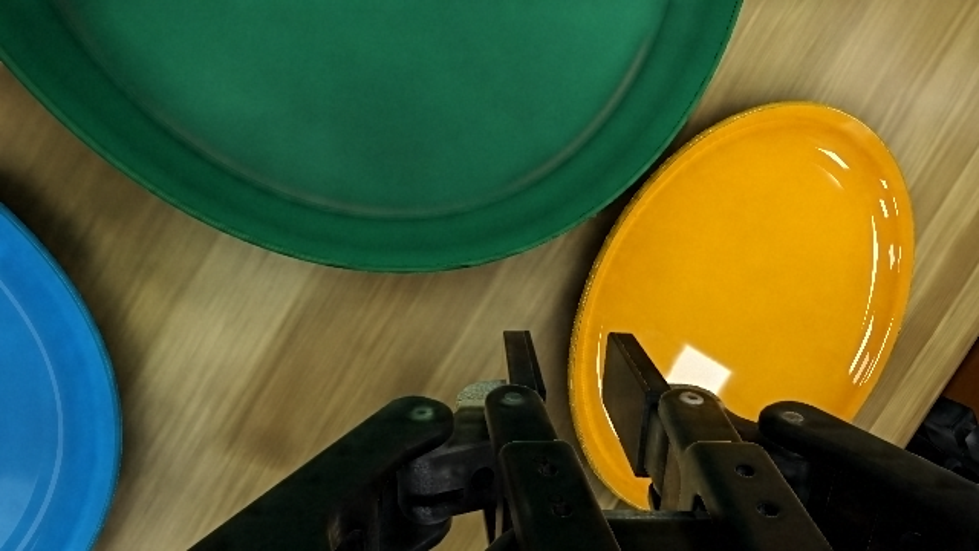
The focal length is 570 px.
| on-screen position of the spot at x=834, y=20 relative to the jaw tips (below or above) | above |
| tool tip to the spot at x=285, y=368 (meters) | 0.085 |
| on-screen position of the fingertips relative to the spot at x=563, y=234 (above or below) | below |
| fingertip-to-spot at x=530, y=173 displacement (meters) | left: 0.009, up: 0.051, forward: 0.022 |
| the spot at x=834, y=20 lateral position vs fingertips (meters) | right: 0.112 |
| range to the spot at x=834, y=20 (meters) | 0.218 |
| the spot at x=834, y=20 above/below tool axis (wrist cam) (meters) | up: 0.101 |
